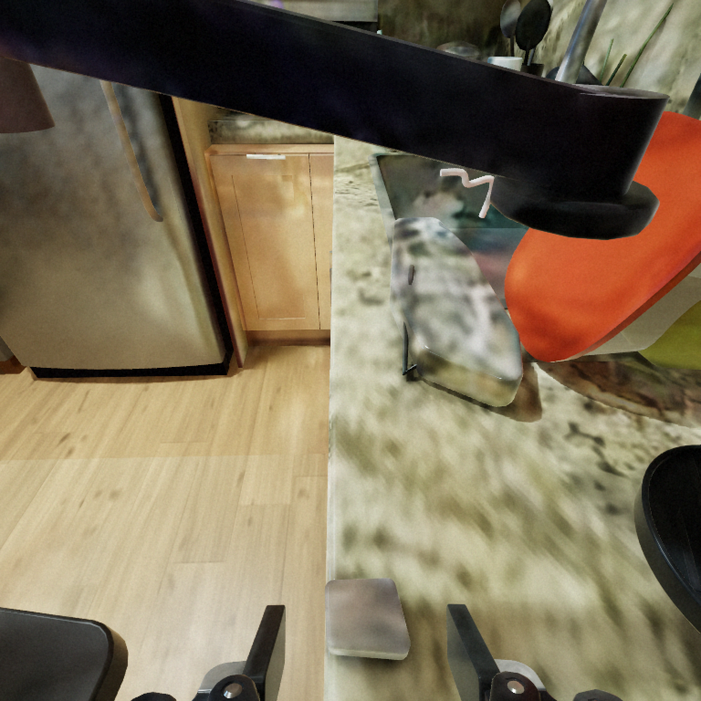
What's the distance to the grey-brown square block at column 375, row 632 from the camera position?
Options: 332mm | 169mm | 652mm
169mm
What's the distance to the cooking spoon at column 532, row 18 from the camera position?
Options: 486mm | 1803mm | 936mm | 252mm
936mm
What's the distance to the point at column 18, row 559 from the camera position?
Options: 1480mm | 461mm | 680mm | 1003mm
1003mm
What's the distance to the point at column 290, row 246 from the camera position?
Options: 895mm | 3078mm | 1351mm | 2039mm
1351mm
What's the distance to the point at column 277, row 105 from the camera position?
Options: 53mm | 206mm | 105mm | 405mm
105mm
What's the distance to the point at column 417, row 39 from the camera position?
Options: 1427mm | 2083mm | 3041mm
1427mm
